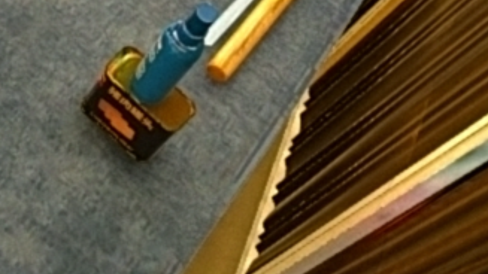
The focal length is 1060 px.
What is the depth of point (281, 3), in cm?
123.0
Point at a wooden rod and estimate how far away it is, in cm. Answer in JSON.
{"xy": [267, 12], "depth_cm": 121.4}
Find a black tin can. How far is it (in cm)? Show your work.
Position in the image: (139, 127)
Endpoints: (101, 73), (171, 137)
Apparent span = sqrt((171 - 101)^2 + (137 - 73)^2) = 95 px
Actual span: about 9.4 cm
Depth = focal length * actual span / apparent span = 1060 * 9.4 / 95 = 104.9 cm
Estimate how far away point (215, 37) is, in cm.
119.7
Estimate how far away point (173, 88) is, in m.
1.018
